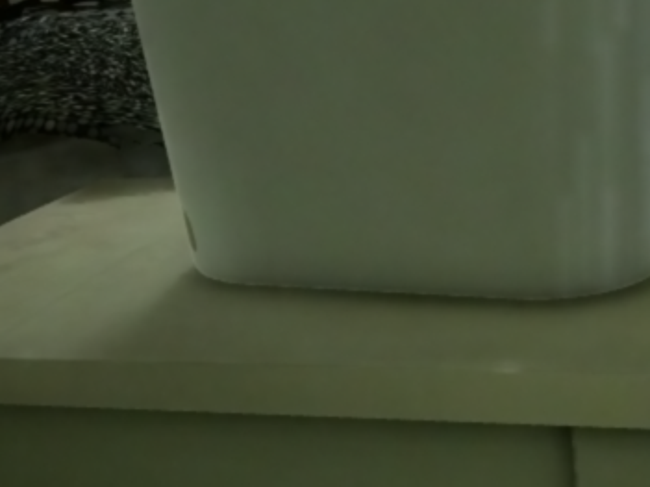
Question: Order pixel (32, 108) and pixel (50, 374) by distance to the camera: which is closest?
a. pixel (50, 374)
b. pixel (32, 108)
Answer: a.

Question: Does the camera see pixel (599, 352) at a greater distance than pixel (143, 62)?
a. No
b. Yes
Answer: a.

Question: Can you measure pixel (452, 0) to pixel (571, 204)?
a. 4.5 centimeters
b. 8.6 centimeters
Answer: b.

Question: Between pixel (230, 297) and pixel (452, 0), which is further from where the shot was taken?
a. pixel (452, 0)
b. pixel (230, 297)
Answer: b.

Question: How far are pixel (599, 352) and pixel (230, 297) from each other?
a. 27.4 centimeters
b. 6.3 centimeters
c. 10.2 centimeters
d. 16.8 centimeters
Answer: d.

